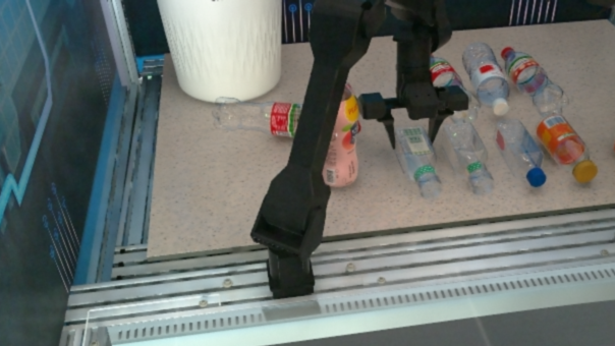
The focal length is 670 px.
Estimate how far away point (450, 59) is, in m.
1.532
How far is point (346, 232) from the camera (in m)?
1.074
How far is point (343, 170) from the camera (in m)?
1.137
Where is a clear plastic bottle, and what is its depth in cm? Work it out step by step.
Location: (518, 140)
Edges: (502, 156), (532, 138)
Size in pixels = sqrt((532 - 502)**2 + (156 - 138)**2) = 35 px
Real size ~ 6.3 cm
Depth = focal length * real size / size in pixels = 670 * 6.3 / 35 = 120.6 cm
